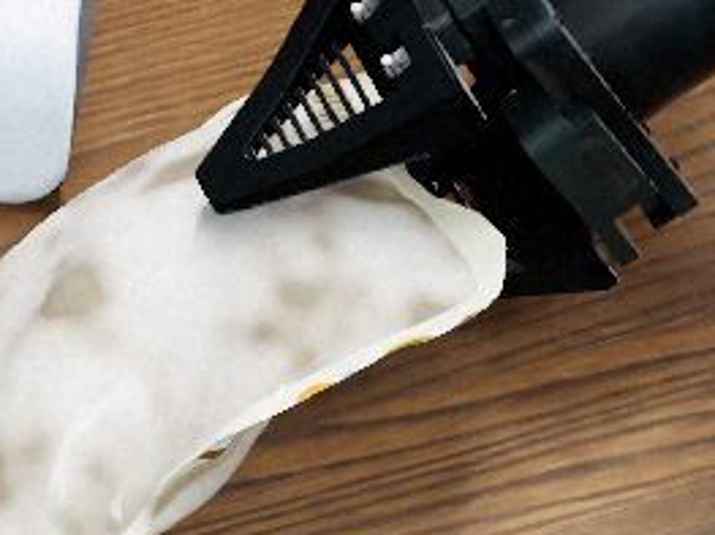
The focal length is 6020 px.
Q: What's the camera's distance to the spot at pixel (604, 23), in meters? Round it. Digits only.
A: 1.6
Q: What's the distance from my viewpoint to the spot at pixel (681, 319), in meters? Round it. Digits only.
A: 1.7
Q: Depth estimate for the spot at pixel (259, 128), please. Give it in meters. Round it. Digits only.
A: 1.6
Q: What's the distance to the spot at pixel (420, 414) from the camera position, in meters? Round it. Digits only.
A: 1.6
